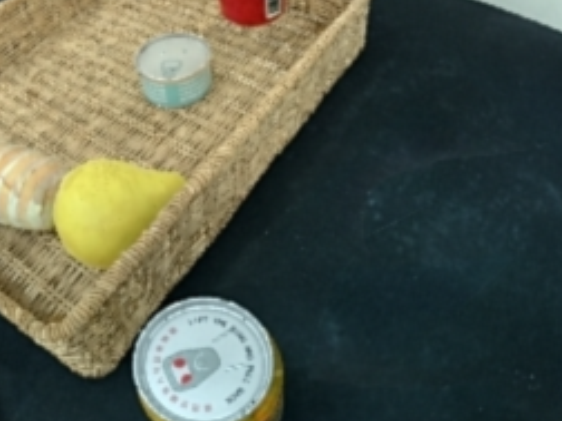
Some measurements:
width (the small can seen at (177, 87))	0.057 m.
